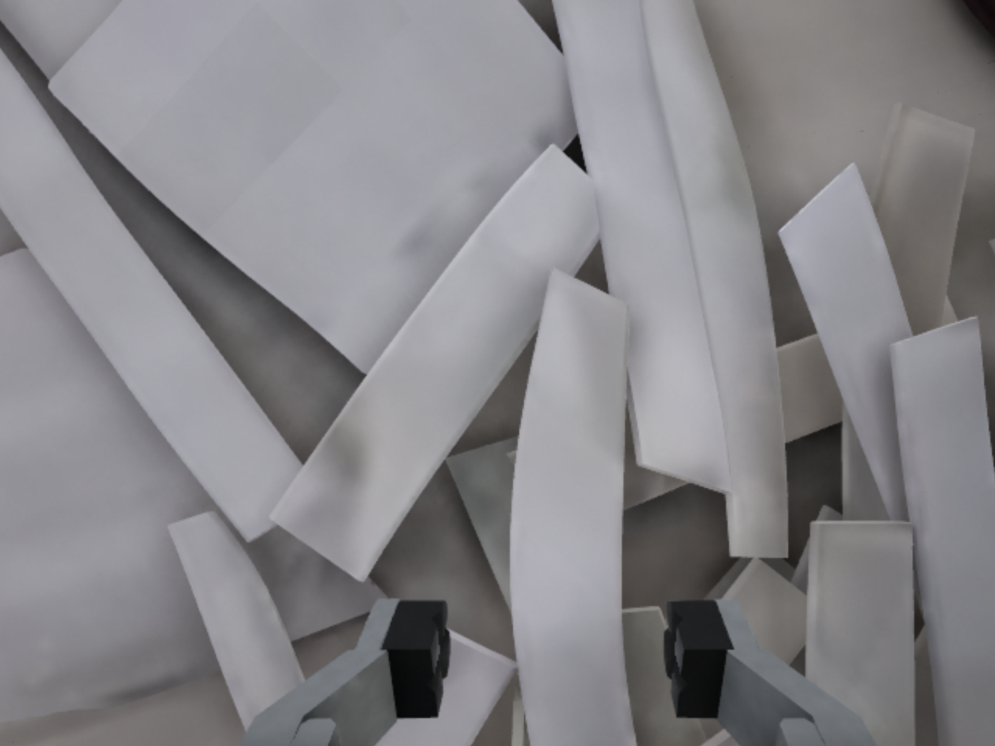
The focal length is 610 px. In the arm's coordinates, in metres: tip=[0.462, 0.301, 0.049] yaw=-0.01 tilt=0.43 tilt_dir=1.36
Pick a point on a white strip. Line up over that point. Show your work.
White strip: at (588, 530)
Going straight down, the gripper lands at: (548, 592)
Gap right in the image ~ 0.011 m
Gap up in the image ~ 0.016 m
Image right, in the arm's axes = (cos(yaw), sin(yaw)) = (cos(-0.01), sin(-0.01)) = (1.000, -0.010)
Image up, in the arm's axes = (-sin(yaw), cos(yaw)) = (0.010, 1.000)
Move = gap right * image right + gap up * image up = 0.011 * (1.000, -0.010) + 0.016 * (0.010, 1.000) = (0.011, 0.016) m
New position = tip + move = (0.462, 0.301) + (0.011, 0.016) = (0.473, 0.317) m
Length of the move = sqrt(0.011**2 + 0.016**2) = 0.019 m
Lined up already (within 0.02 m)? 0.019 < 0.02, so yes
